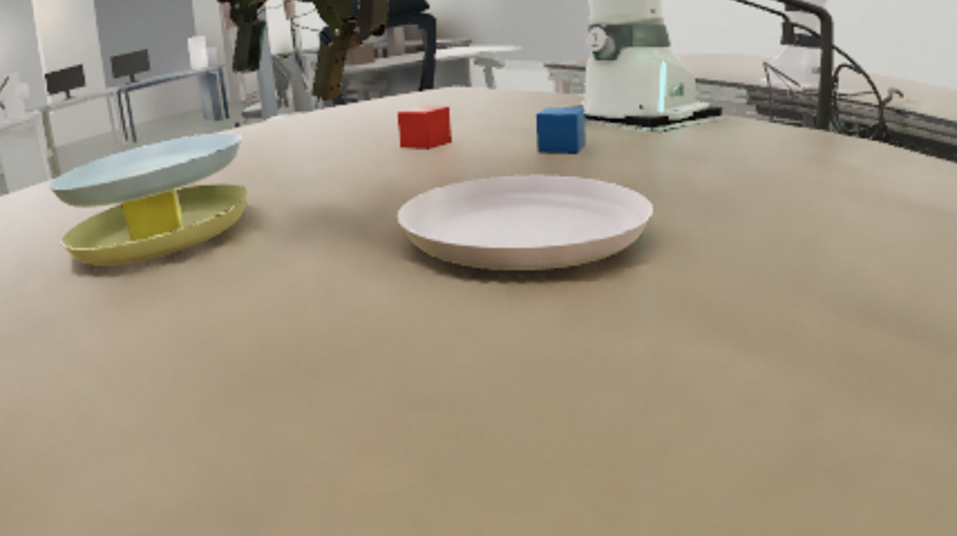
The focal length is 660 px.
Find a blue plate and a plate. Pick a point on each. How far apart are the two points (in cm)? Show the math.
Blue plate: pixel (121, 182), depth ≈ 45.2 cm
Plate: pixel (539, 242), depth ≈ 46.4 cm
Offset in the image plane ≈ 32.7 cm
Depth offset = 46.4 − 45.2 = 1.2 cm
Distance = √(offset in the image plane² + depth offset²) = √(32.7² + 1.2²) = 32.7 cm
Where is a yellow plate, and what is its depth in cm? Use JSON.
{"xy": [224, 206], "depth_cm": 61.4}
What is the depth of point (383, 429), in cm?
27.6
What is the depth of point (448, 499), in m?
0.236
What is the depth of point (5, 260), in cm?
56.9
